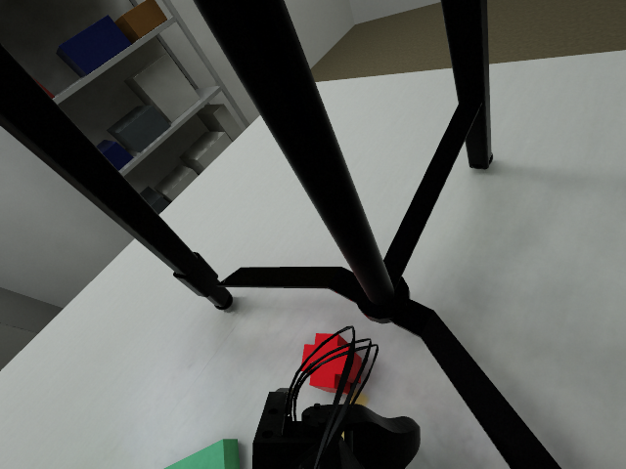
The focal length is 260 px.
Along the depth axis, the spot at pixel (103, 322) lies beyond the spot at pixel (193, 385) by 0.131 m.
Along the depth axis, the spot at pixel (403, 233) lies beyond the spot at pixel (330, 171) by 0.103 m.
Between the spot at pixel (364, 301) and the spot at pixel (430, 237), the nearer to the camera turns out to be the spot at pixel (364, 301).
From the spot at pixel (430, 237) to the spot at pixel (403, 233) it is 0.100 m.
Straight-line distance, the spot at pixel (330, 171) to the spot at pixel (103, 322): 0.504 m.
